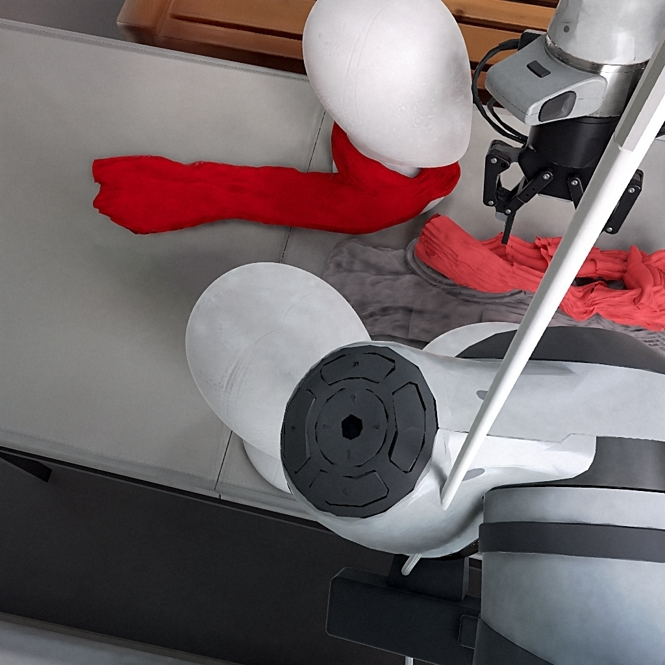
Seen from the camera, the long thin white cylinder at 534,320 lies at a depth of 15 cm.
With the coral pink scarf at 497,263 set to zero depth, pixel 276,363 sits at -24 cm.
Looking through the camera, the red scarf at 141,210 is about 102 cm away.
